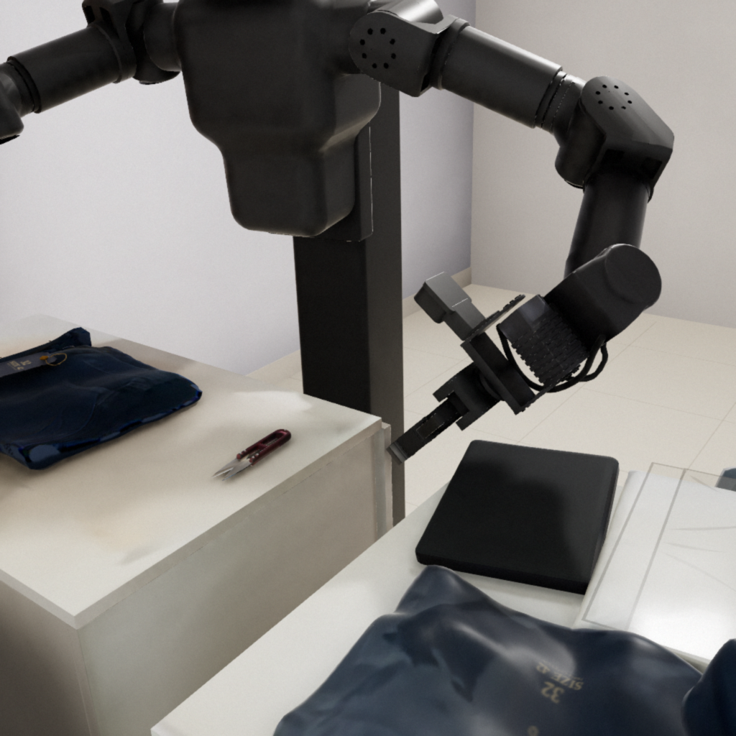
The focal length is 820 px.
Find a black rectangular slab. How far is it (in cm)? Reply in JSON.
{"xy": [495, 527], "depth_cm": 84.3}
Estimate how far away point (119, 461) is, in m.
0.92
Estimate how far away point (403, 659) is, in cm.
63.3
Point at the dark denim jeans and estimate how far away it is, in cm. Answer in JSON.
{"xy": [66, 406], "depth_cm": 98.4}
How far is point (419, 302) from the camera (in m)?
0.91
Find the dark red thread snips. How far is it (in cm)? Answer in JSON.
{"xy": [285, 436], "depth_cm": 93.8}
